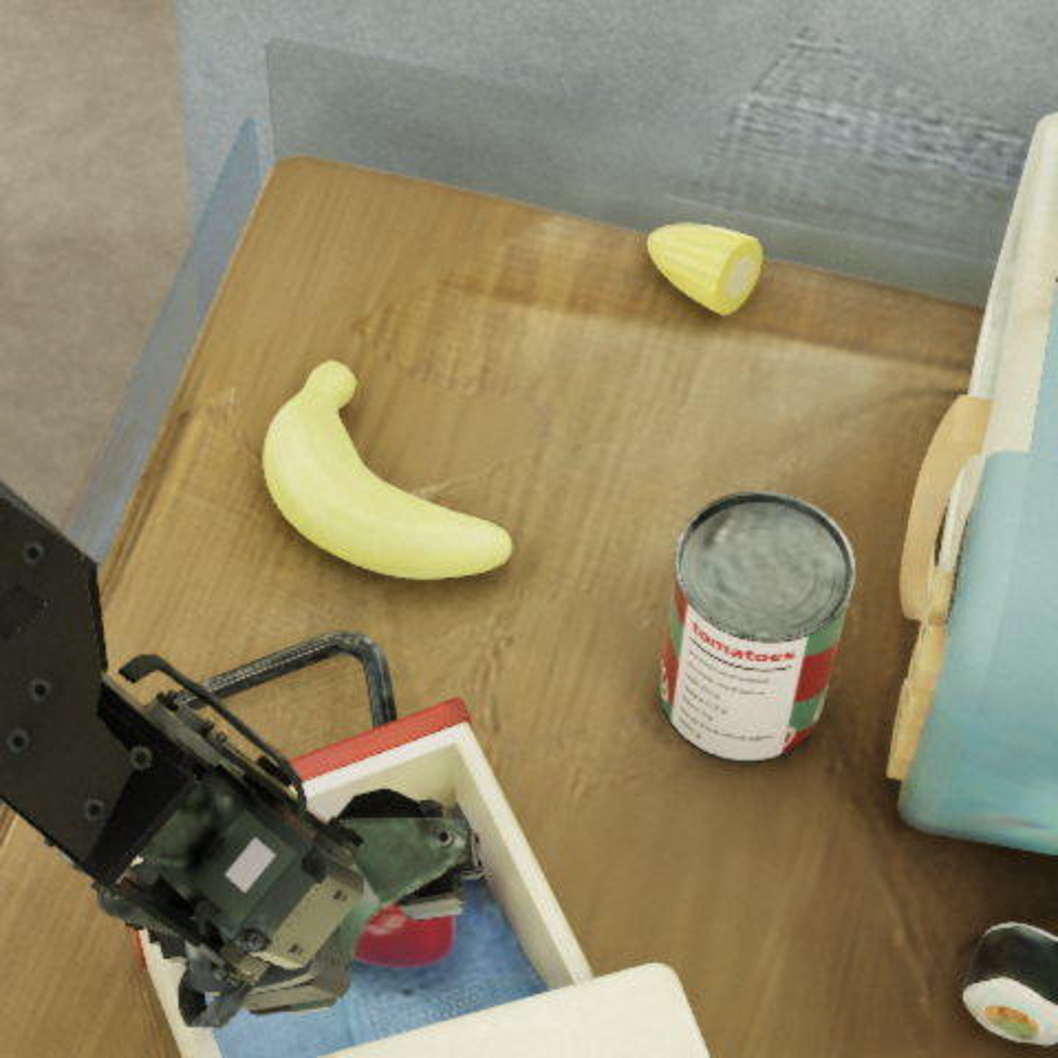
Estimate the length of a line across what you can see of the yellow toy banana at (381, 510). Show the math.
Real size ≈ 8.7 cm
Opposite edges: (282, 408), (446, 577)
Size in pixels = √((446 − 282)² + (577 − 408)²) = 235 px
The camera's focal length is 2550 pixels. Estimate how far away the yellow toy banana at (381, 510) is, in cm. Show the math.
Distance = focal length × real size ÷ size in pixels = 2550 × 8.7 ÷ 235 = 94.4 cm
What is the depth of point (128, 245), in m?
1.858
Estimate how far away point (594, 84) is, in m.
1.019
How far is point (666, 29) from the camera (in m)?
0.991
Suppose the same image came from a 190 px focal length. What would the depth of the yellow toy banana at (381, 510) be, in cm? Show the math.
Distance = focal length × real size ÷ size in pixels = 190 × 8.7 ÷ 235 = 7.0 cm
